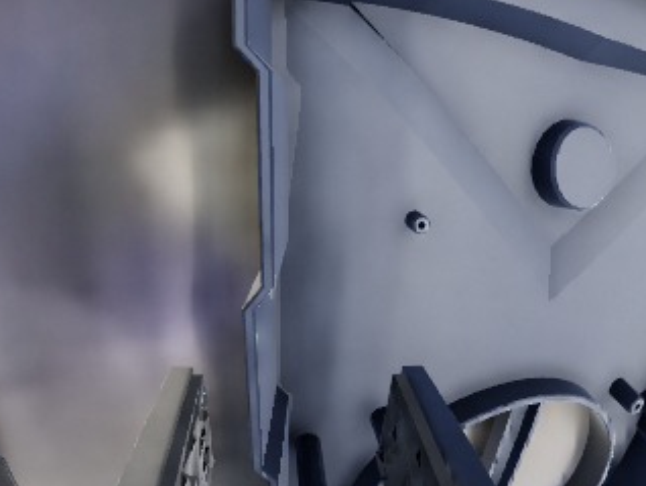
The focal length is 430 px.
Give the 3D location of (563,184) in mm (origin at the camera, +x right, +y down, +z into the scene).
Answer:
(58, -15, 93)

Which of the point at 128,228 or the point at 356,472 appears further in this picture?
the point at 356,472

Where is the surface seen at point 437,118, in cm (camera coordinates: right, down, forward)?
(2.6, -2.8, 9.2)

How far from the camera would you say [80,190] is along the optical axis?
0.09 meters

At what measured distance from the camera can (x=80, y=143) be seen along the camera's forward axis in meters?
0.09

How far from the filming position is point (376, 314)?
102 millimetres

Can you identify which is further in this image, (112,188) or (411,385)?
(112,188)

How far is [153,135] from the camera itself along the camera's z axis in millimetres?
92

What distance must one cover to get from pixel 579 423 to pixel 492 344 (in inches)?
2.86

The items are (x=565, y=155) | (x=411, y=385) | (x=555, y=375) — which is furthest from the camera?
(x=555, y=375)

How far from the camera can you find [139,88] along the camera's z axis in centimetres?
8.9

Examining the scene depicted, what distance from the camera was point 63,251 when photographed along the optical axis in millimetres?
96

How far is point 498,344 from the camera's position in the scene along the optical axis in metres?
0.11

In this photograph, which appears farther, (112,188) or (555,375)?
(555,375)

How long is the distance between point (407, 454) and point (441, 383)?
5.5 cm

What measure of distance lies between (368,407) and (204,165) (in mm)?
76

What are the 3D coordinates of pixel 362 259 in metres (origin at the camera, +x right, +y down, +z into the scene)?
(0.009, 0.004, 0.097)

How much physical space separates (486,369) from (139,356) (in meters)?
0.10

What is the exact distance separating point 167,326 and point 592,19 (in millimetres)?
130

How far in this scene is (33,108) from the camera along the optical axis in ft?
0.28

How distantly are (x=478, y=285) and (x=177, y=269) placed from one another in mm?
75

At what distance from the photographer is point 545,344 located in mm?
113

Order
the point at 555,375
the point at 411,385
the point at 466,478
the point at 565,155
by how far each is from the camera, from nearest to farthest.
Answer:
1. the point at 466,478
2. the point at 411,385
3. the point at 565,155
4. the point at 555,375
